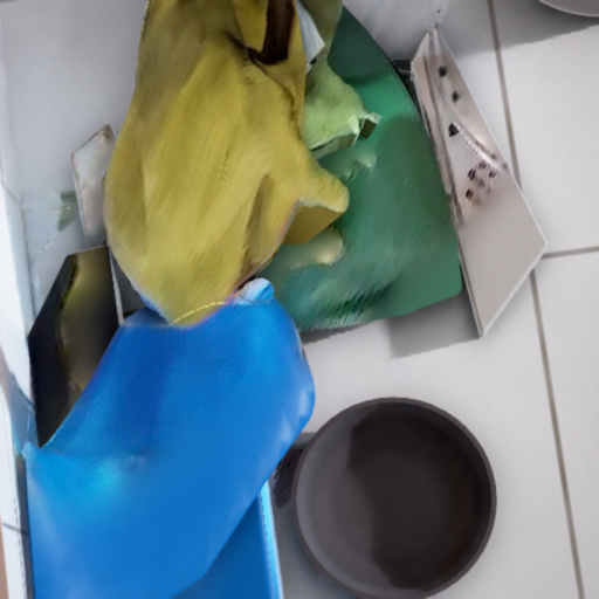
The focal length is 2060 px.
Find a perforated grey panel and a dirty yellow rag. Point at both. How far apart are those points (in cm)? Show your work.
Perforated grey panel: at (477, 186), depth ≈ 120.2 cm
Dirty yellow rag: at (181, 165), depth ≈ 115.0 cm
Gap in the image plane ≈ 17.0 cm
Depth gap = 120.2 − 115.0 = 5.2 cm
Straight-line distance = √(gap in the image plane² + depth gap²) = √(17.0² + 5.2²) = 17.8 cm
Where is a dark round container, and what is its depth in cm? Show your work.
Pixel: (363, 496)
Opposite edges: (291, 497), (497, 497)
Span in pixels = 497 − 291 = 206 px
Physical span ≈ 11.6 cm
Depth = focal length × physical span / span in pixels = 2060 × 11.6 / 206 = 116.0 cm
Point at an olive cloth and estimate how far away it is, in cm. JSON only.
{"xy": [330, 11], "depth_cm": 119.6}
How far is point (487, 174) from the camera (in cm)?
120.3
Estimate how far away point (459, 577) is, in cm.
115.5
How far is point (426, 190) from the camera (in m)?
1.196
